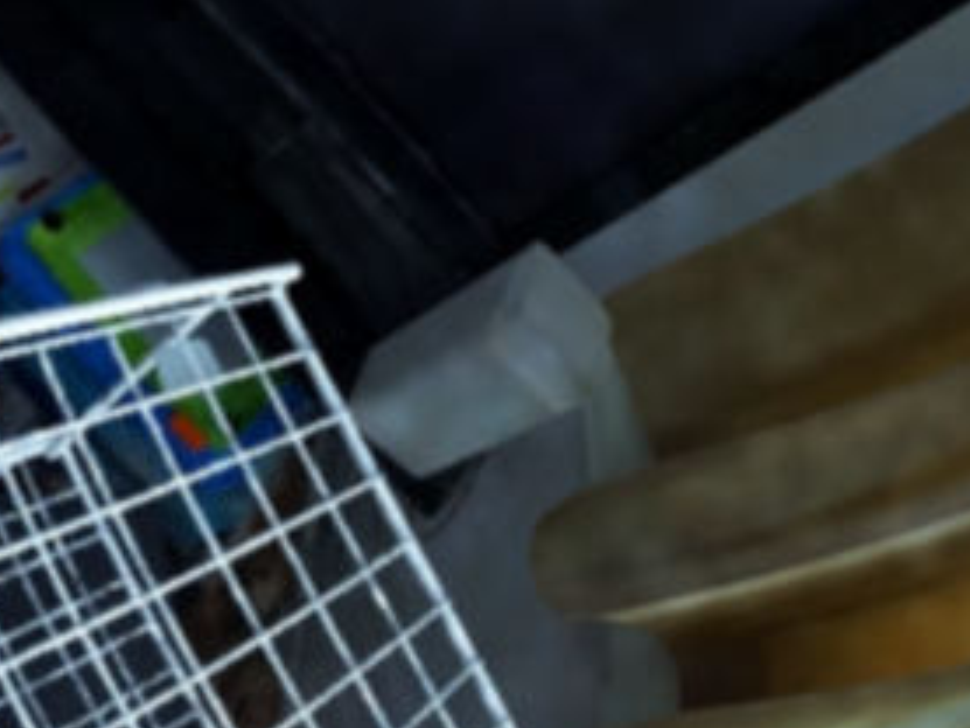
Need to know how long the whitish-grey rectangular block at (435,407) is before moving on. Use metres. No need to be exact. Tip to tip, the whitish-grey rectangular block at (435,407) measures about 0.22m.
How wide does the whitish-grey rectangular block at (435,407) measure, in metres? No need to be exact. For the whitish-grey rectangular block at (435,407), the width is 0.13m.
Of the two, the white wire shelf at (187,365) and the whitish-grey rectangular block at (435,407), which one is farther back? Comparing the whitish-grey rectangular block at (435,407) and the white wire shelf at (187,365), the more distant object is the whitish-grey rectangular block.
